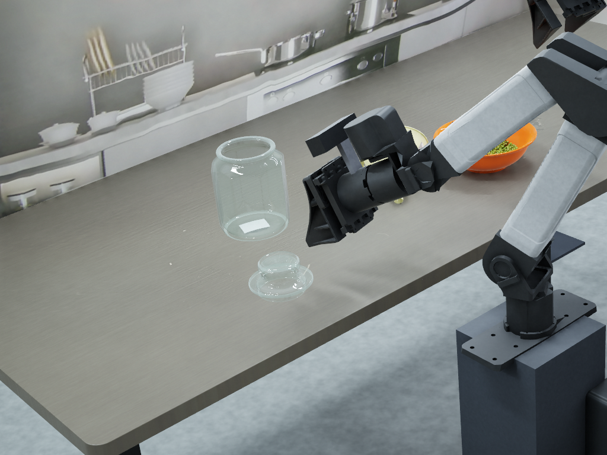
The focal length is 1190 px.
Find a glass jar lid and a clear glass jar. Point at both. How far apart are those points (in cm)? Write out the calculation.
Glass jar lid: at (284, 275), depth ≈ 170.4 cm
Clear glass jar: at (258, 177), depth ≈ 183.6 cm
Gap in the image plane ≈ 15.1 cm
Depth gap = 183.6 − 170.4 = 13.2 cm
Straight-line distance = √(gap in the image plane² + depth gap²) = √(15.1² + 13.2²) = 20.1 cm
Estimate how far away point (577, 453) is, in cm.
163.7
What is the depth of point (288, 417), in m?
2.713
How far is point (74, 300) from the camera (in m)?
1.786
